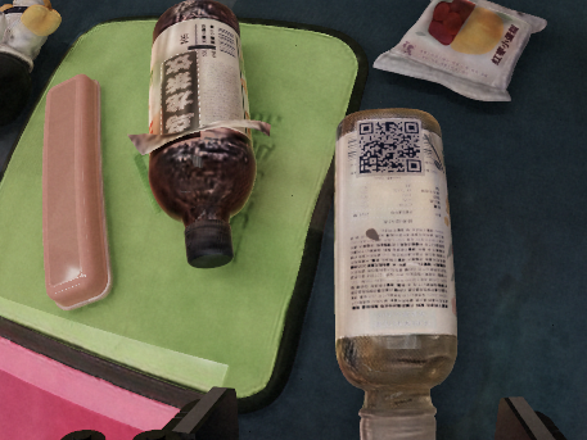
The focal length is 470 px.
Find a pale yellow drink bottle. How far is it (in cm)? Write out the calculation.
Location: (393, 257)
Edge pixels: (335, 259), (453, 257)
Apparent size = sqrt((453 - 335)^2 + (259 - 257)^2) = 118 px
Physical size: about 5.9 cm
Depth = focal length * physical size / apparent size = 470 * 5.9 / 118 = 23.5 cm
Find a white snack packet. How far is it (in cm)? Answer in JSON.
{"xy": [475, 48], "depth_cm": 29.1}
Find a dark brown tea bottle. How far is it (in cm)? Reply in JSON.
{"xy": [183, 166], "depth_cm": 23.7}
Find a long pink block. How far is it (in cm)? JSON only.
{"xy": [71, 164], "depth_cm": 28.7}
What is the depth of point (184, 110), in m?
0.245
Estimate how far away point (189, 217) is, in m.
0.248
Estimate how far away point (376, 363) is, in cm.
21.1
